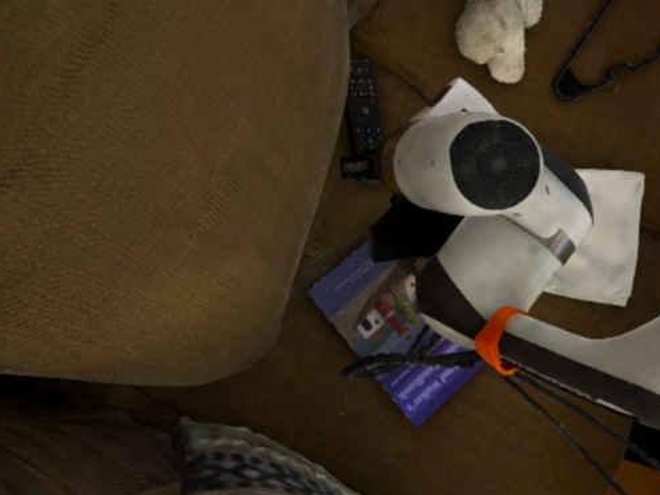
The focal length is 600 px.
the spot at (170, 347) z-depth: 450 millimetres
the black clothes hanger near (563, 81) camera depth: 877 millimetres
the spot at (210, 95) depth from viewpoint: 401 millimetres
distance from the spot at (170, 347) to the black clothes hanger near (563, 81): 705 millimetres
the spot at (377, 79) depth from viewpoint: 832 millimetres
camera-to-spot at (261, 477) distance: 582 millimetres
